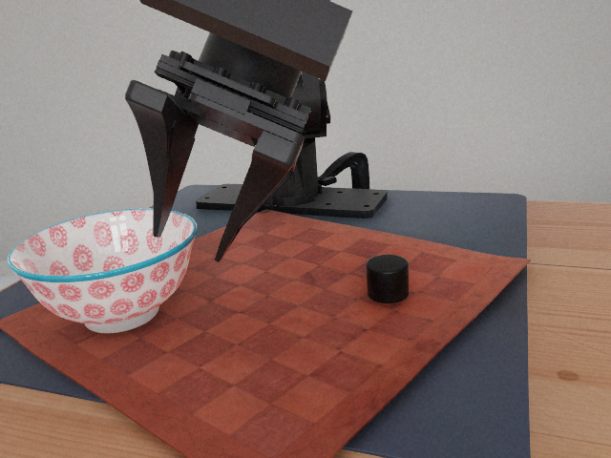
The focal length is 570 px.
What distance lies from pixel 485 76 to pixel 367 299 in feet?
6.169

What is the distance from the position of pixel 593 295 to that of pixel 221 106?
0.917 feet

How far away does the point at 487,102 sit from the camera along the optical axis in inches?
82.87

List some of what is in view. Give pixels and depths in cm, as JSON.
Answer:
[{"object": "black cylinder", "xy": [390, 270], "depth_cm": 37.9}, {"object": "white bowl", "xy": [98, 281], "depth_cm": 32.7}]

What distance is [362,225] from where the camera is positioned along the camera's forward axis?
21.18 inches

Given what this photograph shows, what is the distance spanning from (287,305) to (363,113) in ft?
5.921

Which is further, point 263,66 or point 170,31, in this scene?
point 170,31

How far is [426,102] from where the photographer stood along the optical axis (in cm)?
210.6

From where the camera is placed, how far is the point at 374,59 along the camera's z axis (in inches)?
80.83

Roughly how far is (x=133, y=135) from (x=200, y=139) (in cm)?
25.5

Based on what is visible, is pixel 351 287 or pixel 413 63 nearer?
pixel 351 287

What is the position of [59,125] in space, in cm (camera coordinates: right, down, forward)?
(-92.1, -38.8, 214.4)

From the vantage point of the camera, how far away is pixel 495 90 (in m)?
2.089

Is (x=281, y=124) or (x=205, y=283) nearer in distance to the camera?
(x=281, y=124)

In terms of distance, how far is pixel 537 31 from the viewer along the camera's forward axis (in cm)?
201.7

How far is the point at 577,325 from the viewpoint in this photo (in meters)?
0.354

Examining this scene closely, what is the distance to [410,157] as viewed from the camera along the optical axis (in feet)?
7.153

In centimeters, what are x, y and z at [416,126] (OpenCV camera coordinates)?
(41.6, -38.3, 213.7)
